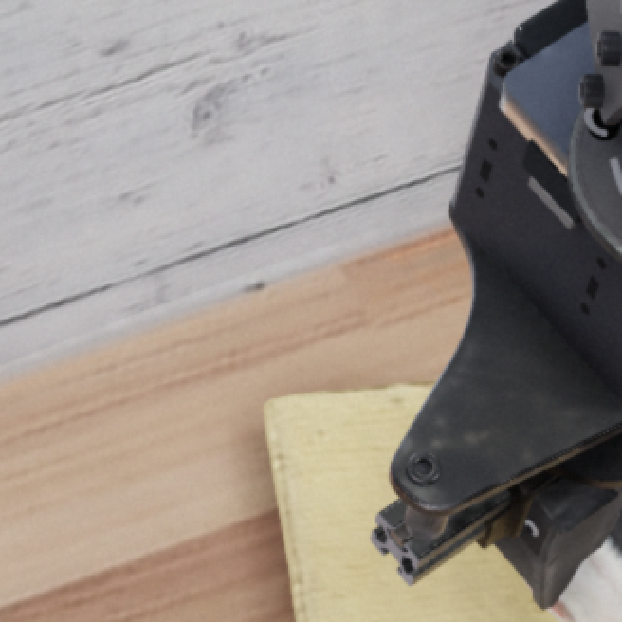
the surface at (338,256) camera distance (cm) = 64.1
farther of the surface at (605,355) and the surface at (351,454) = surface at (351,454)
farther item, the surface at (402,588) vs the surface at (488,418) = surface at (402,588)
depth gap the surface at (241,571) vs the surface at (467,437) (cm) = 10.6
